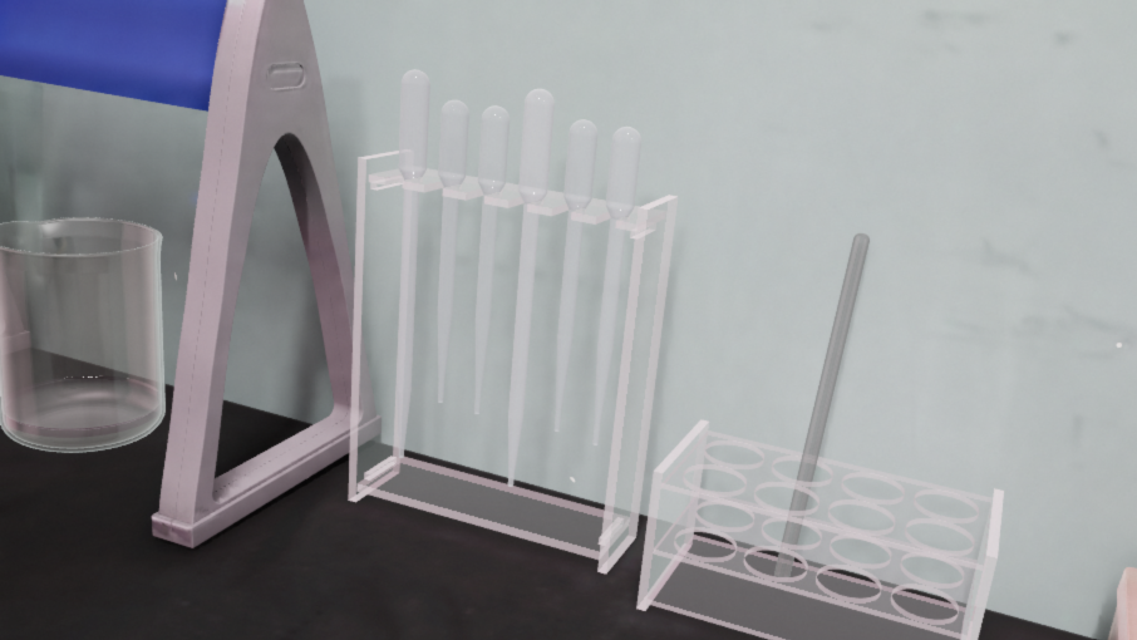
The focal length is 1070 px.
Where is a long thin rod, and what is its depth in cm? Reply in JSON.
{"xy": [813, 428], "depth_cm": 53.5}
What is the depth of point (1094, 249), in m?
0.50
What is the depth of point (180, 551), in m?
0.53
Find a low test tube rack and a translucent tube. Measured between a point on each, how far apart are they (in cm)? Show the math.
Low test tube rack: pixel (870, 619), depth ≈ 52.5 cm
Translucent tube: pixel (495, 132), depth ≈ 51.9 cm
Difference in the image plane ≈ 29.9 cm
Depth difference = 52.5 − 51.9 = 0.6 cm
Distance = √(difference in the image plane² + depth difference²) = √(29.9² + 0.6²) = 29.9 cm
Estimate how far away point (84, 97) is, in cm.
68.5
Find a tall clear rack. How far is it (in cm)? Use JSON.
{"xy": [453, 497], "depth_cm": 58.8}
